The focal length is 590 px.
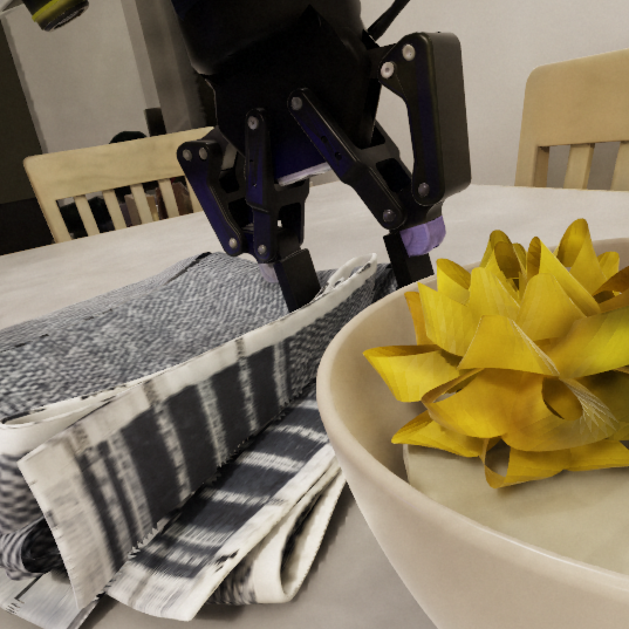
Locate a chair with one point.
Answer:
[102, 165]

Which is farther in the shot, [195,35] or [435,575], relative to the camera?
[195,35]

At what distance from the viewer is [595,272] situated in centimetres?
13.5

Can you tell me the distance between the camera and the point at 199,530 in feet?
0.587

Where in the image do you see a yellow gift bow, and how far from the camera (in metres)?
(533, 318), 0.117 metres

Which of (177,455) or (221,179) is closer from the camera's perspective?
(177,455)

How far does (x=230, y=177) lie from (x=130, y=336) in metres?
0.094

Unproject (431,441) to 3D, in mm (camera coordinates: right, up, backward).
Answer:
(26, -28, -131)

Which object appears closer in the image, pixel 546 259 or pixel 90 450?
pixel 546 259

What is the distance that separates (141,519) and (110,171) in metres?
1.326

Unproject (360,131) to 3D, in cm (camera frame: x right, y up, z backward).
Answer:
(1.8, 7.3, -23.9)

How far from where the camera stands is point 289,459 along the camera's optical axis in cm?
19.9

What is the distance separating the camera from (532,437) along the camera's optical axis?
10.7 centimetres

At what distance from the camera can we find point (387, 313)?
0.539 feet

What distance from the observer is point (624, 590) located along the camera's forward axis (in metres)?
0.060

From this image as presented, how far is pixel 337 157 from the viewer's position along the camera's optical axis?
23.3 cm

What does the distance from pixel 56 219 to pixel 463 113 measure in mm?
1242

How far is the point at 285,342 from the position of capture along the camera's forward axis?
22.6 cm

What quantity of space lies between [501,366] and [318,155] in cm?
16.0
